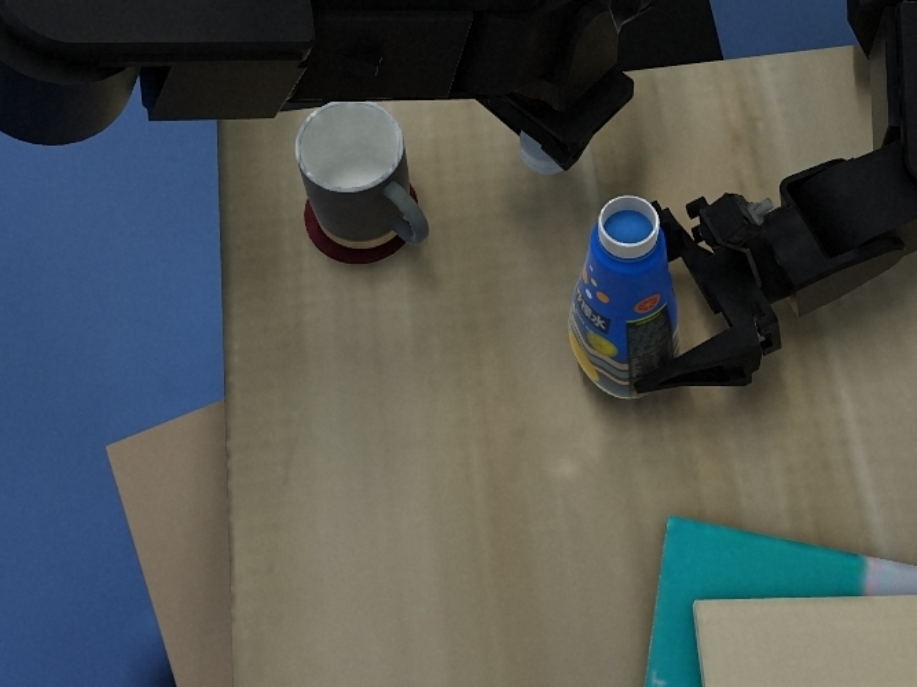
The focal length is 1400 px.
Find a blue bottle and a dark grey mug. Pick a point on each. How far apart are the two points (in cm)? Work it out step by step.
Blue bottle: pixel (633, 260), depth ≈ 83.4 cm
Dark grey mug: pixel (358, 202), depth ≈ 102.5 cm
Gap across the image ≈ 16.2 cm
Depth gap = 102.5 − 83.4 = 19.1 cm
Distance = √(gap across the image² + depth gap²) = √(16.2² + 19.1²) = 25.0 cm
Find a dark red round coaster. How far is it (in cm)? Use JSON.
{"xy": [395, 245], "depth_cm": 109.8}
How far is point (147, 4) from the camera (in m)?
0.722
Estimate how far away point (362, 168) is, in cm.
111.4
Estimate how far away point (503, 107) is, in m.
0.967
